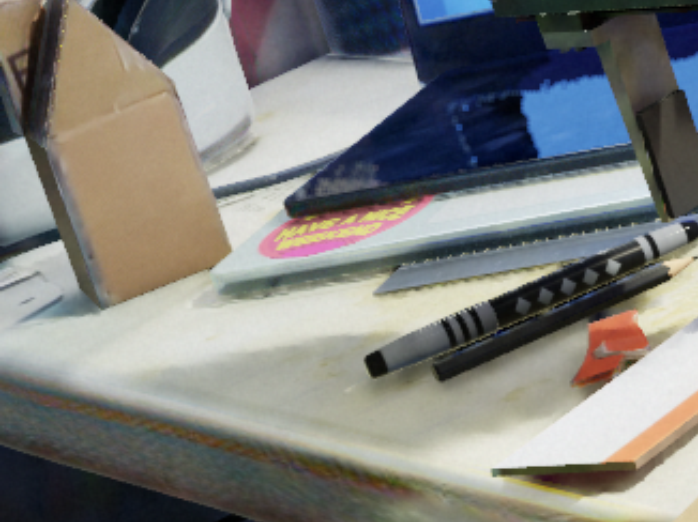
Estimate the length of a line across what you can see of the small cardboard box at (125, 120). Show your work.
Actual size ≈ 7.0 cm
Edge pixels: (32, 158), (179, 99)
Size in the image = √((179 − 32)² + (158 − 99)²) = 158 px
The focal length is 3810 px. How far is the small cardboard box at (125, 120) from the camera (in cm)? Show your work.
Depth = focal length × actual size / size in the image = 3810 × 7.0 / 158 = 168.8 cm
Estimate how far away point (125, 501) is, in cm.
190.4
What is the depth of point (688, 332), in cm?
131.9
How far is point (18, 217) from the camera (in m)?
1.74
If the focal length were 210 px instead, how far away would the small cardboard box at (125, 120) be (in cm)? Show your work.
Depth = focal length × actual size / size in the image = 210 × 7.0 / 158 = 9.3 cm
